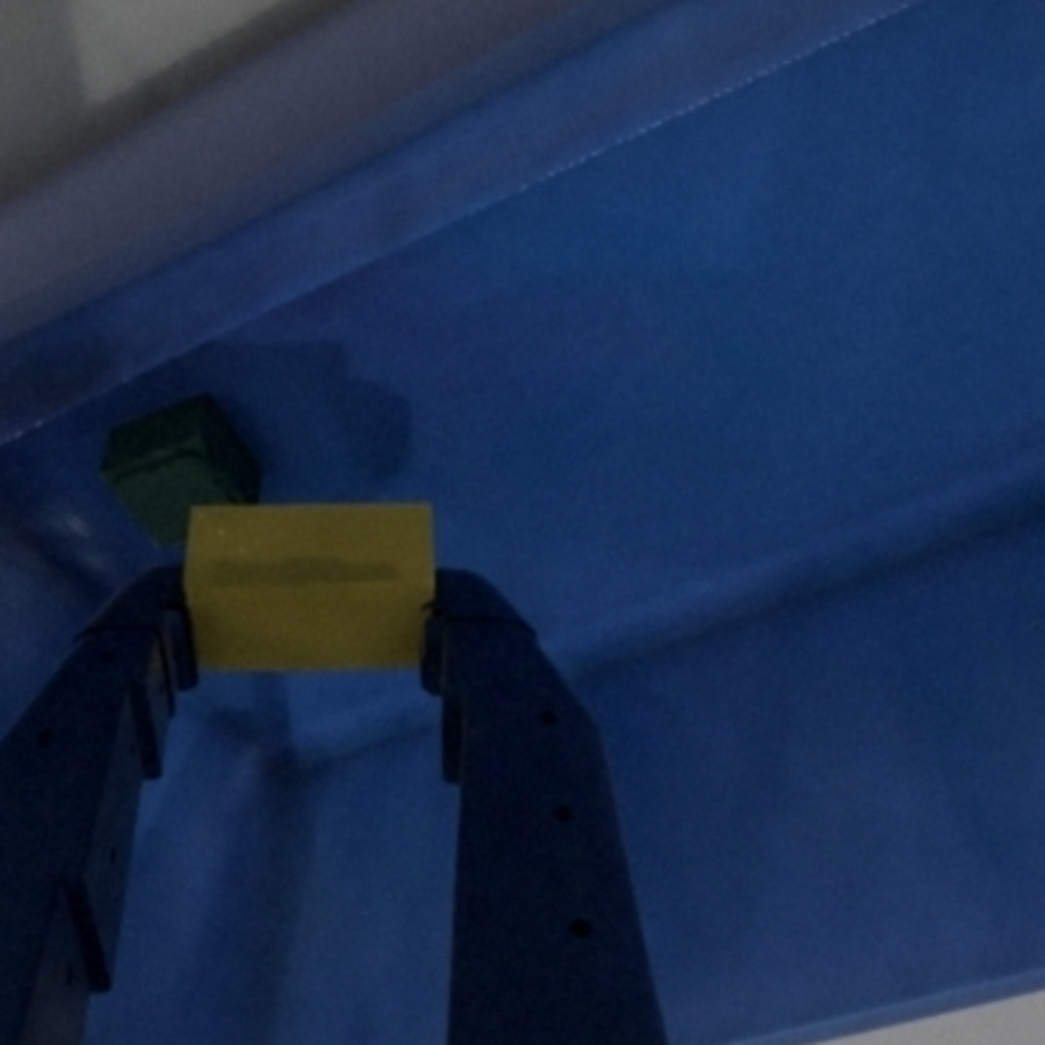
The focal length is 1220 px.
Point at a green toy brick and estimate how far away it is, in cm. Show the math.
Position in the image: (176, 471)
Endpoints: (120, 501), (241, 438)
Size in pixels = sqrt((241 - 120)**2 + (501 - 438)**2) = 136 px
True size ~ 1.9 cm
Depth = focal length * true size / size in pixels = 1220 * 1.9 / 136 = 17.0 cm
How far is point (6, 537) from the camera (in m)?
0.183
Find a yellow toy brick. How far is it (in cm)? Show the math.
Position in the image: (314, 553)
Endpoints: (183, 587), (434, 587)
Size in pixels = 434 - 183 = 251 px
True size ~ 2.4 cm
Depth = focal length * true size / size in pixels = 1220 * 2.4 / 251 = 11.7 cm
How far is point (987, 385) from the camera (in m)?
0.165
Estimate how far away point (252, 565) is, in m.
0.117
